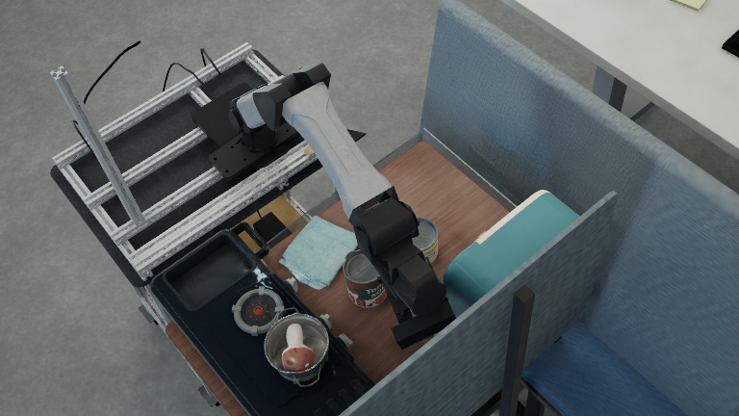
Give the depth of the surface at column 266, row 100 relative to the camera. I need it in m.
Depth: 1.2 metres.
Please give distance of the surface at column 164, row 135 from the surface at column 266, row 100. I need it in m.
The distance is about 0.6 metres.
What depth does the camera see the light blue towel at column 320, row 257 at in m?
Estimated at 1.5 metres.
